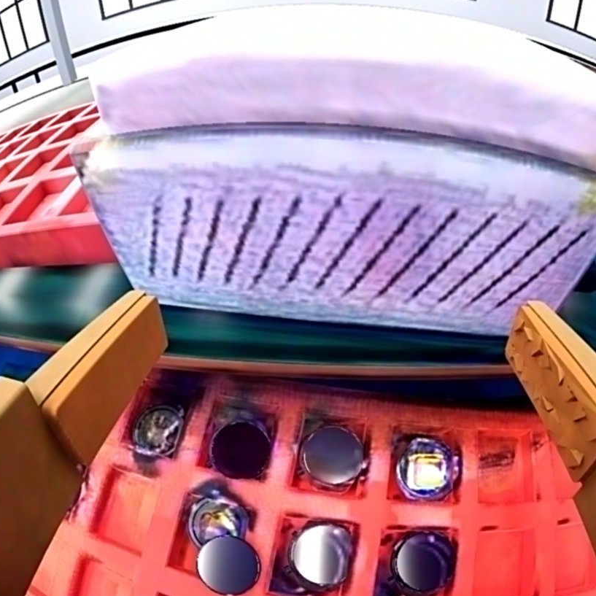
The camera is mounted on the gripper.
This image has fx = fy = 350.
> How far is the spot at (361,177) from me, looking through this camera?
11.2 cm
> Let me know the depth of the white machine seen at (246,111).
9.9 cm
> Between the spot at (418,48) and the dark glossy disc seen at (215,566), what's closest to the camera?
The spot at (418,48)
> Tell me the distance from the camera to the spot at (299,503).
21.1 cm
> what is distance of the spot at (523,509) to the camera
18.6 cm
